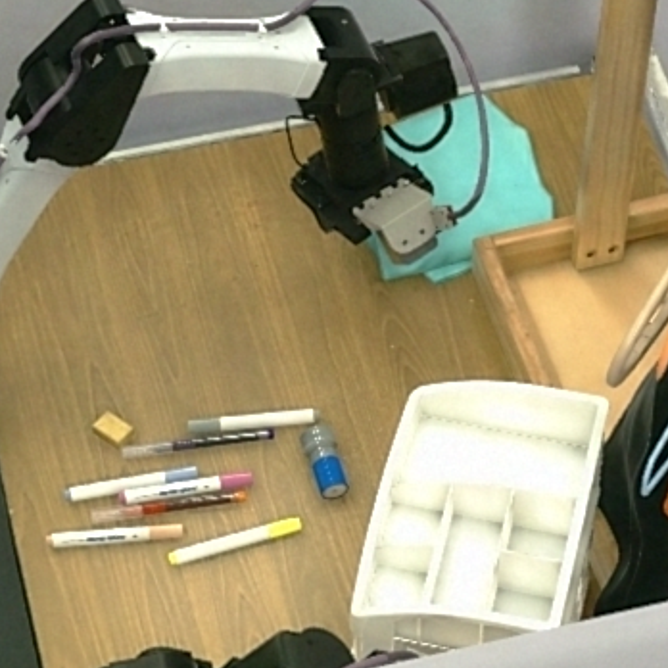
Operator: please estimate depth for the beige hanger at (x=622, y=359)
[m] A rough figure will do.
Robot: 2.3
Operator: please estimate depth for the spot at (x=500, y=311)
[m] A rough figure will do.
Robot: 2.8
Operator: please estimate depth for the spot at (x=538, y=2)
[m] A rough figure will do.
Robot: 3.0
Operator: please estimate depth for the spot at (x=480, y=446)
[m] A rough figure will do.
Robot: 2.5
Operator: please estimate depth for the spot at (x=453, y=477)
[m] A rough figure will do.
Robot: 2.5
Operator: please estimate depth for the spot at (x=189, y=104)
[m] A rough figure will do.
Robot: 3.0
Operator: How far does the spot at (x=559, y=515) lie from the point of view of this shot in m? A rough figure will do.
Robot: 2.5
